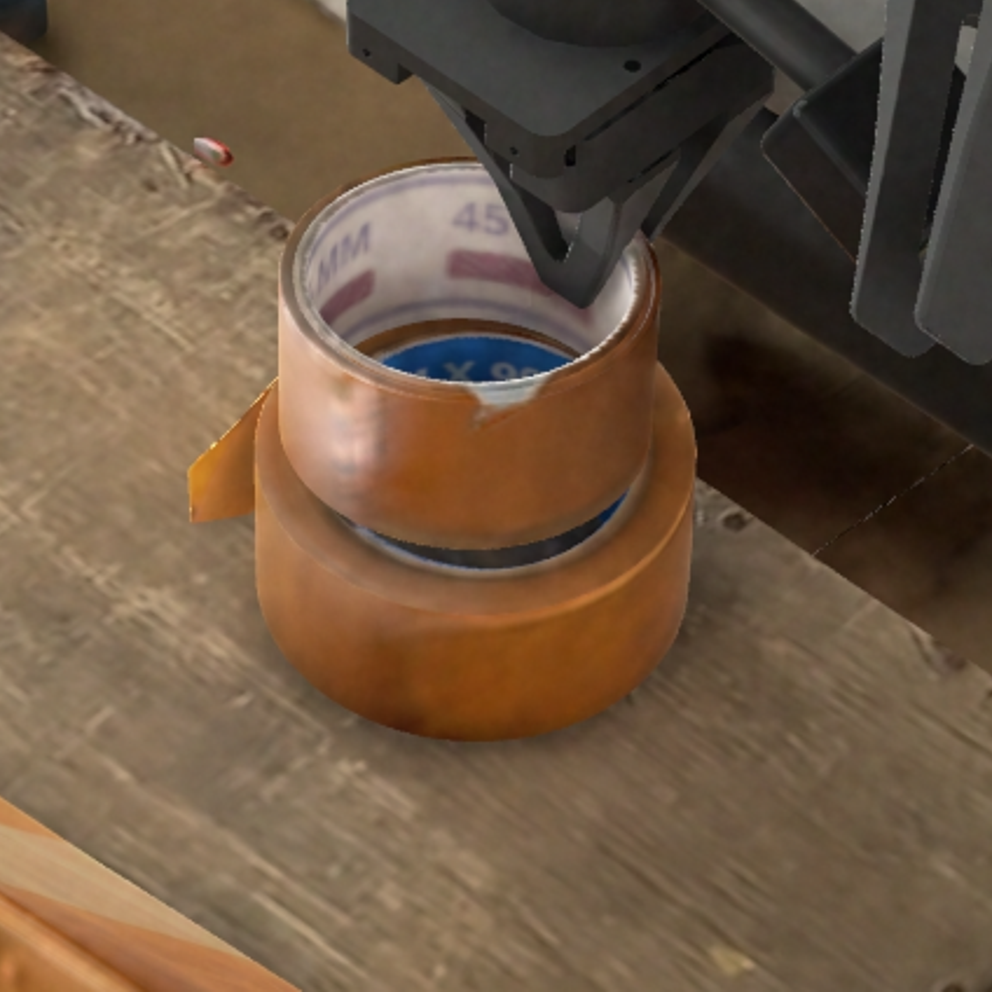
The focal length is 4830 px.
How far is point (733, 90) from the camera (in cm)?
109.0
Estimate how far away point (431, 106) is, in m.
1.695
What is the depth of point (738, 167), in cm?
152.7
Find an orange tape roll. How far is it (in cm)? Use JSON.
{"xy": [520, 483], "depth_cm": 109.9}
